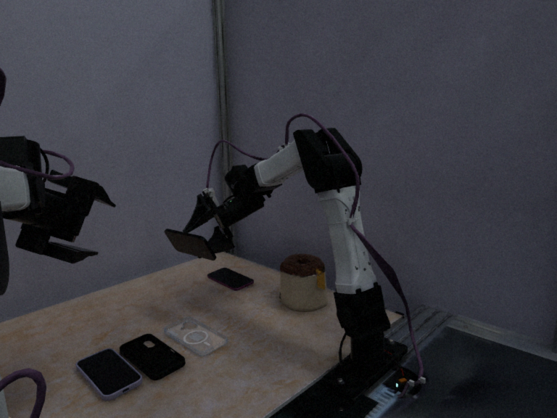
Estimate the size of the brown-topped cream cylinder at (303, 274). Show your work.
Real span ≈ 14.9 cm
Edge pixels: (303, 253), (303, 311)
Span in pixels = 311 − 253 = 58 px
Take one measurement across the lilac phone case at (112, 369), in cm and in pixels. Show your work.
Real span ≈ 8.2 cm
Edge pixels: (92, 387), (124, 359)
Span in pixels = √((124 − 92)² + (387 − 359)²) = 43 px
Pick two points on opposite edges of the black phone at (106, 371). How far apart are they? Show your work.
Real span ≈ 7.3 cm
Edge pixels: (94, 383), (121, 359)
Span in pixels = √((121 − 94)² + (383 − 359)²) = 36 px
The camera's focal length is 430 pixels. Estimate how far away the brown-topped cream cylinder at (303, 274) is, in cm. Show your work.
Depth = focal length × real span / span in pixels = 430 × 14.9 / 58 = 110.5 cm
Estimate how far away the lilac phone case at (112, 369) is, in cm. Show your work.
Depth = focal length × real span / span in pixels = 430 × 8.2 / 43 = 82.0 cm
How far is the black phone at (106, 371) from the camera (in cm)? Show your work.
Depth = focal length × real span / span in pixels = 430 × 7.3 / 36 = 87.2 cm
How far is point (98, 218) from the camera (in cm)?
120.9
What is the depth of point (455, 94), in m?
0.93
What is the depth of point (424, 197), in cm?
102.2
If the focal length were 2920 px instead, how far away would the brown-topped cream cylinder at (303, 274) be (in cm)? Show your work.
Depth = focal length × real span / span in pixels = 2920 × 14.9 / 58 = 750.1 cm
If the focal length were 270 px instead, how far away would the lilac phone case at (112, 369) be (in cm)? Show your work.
Depth = focal length × real span / span in pixels = 270 × 8.2 / 43 = 51.5 cm
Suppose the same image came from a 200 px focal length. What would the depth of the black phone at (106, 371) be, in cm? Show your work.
Depth = focal length × real span / span in pixels = 200 × 7.3 / 36 = 40.6 cm
